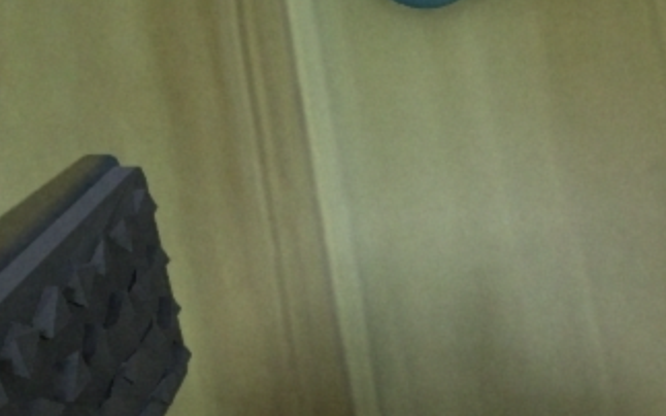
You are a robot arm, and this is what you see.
Question: Can you estimate how far the surface at (359, 13) is from the surface at (97, 165) (metres)?
Answer: Approximately 0.214m.

Question: Would you say the surface at (120, 239) or the surface at (363, 217) is farther from the camera?
Answer: The surface at (363, 217).

Question: Taking 0.048m as the threshold, is the surface at (97, 165) beyond it from the camera? (yes/no)
Answer: Yes.

Question: the depth at the surface at (631, 377) (metres)?
Answer: Approximately 0.236m.

Question: So how far away from us is the surface at (603, 52) in this picture (metres)?
Answer: Approximately 0.253m.

Question: What's the camera's distance to the surface at (238, 219) (metres)?
Answer: Approximately 0.267m.

Question: Under 0.11m from the camera, the surface at (359, 13)? (yes/no)
Answer: No.

Question: The surface at (120, 239) to the surface at (238, 219), how far (metres)?
Answer: Approximately 0.203m.

